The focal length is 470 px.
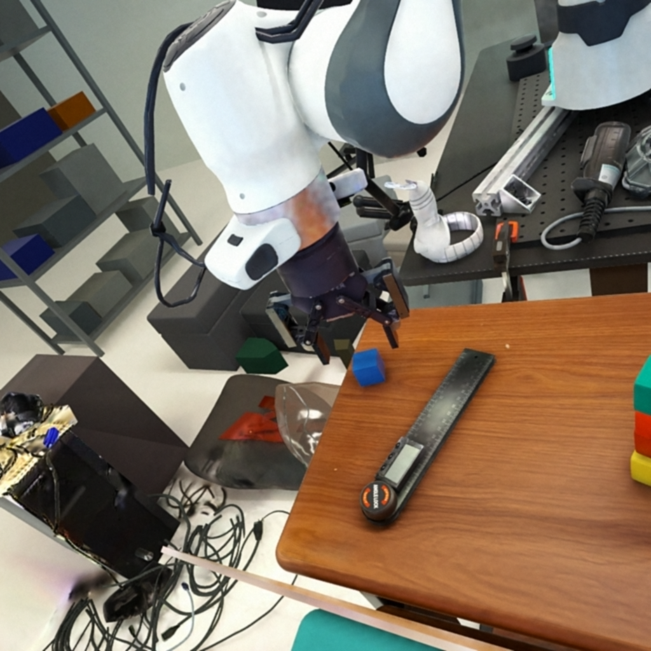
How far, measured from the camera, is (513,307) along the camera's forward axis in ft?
1.831

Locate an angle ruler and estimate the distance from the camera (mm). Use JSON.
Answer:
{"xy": [444, 411], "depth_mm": 478}

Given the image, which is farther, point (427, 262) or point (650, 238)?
point (427, 262)

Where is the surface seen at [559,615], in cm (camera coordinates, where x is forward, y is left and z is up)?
(32.9, -16.3, -20.1)

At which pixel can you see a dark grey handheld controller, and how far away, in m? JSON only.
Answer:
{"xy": [601, 180], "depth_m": 0.618}

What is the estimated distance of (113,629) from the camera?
1320mm

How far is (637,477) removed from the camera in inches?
14.36

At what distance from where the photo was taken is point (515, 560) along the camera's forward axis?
0.365 metres

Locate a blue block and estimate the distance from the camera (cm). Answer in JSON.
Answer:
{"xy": [370, 362], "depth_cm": 54.5}

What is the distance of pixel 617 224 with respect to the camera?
59.5cm

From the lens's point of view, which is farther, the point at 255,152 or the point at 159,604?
the point at 159,604

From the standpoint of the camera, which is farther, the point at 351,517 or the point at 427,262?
the point at 427,262

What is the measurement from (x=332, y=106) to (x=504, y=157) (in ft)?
1.708

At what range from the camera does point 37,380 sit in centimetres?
148.8

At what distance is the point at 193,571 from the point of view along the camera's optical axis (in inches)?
53.49

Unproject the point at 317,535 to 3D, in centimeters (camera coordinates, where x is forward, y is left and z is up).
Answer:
(44.7, 0.7, -19.8)

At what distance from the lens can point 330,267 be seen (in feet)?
1.431

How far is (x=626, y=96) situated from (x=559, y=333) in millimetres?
427

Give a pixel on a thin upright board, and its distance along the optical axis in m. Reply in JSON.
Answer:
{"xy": [377, 620], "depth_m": 0.227}

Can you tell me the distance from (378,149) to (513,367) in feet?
0.930

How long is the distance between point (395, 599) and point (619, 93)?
0.733 metres

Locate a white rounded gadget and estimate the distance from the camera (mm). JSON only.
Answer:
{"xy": [433, 245], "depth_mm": 685}
